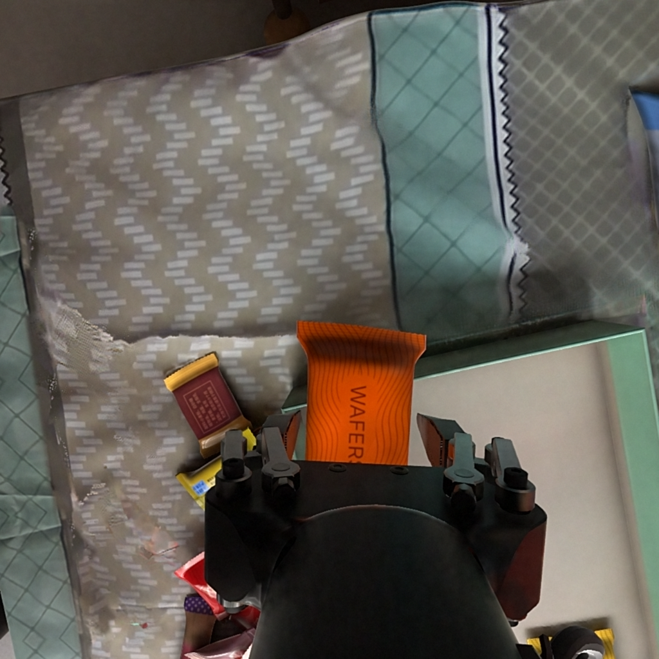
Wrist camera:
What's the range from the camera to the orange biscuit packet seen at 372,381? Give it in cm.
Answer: About 20.8 cm.
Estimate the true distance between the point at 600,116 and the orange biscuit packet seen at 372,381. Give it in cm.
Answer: About 25.3 cm.
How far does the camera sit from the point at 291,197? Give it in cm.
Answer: About 30.4 cm.
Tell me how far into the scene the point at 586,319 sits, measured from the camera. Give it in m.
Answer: About 0.295 m.
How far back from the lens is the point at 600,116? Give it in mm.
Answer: About 289 mm.
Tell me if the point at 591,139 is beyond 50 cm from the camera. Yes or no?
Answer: No.
